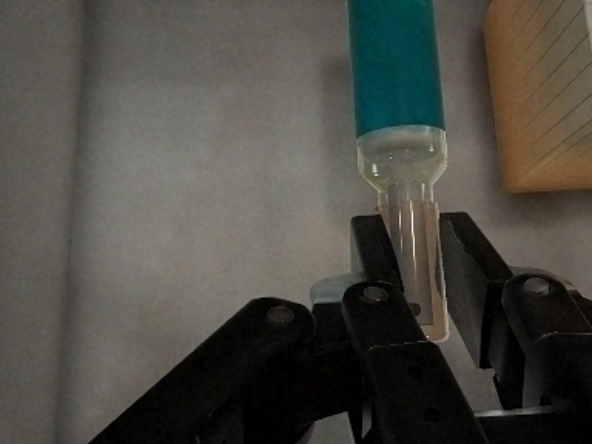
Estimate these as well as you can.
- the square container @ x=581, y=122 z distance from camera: 16.6 centimetres
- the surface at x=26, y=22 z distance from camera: 19.3 centimetres
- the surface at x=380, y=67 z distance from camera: 17.0 centimetres
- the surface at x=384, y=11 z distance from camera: 17.2 centimetres
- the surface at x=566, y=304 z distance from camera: 12.2 centimetres
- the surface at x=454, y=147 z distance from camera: 23.5 centimetres
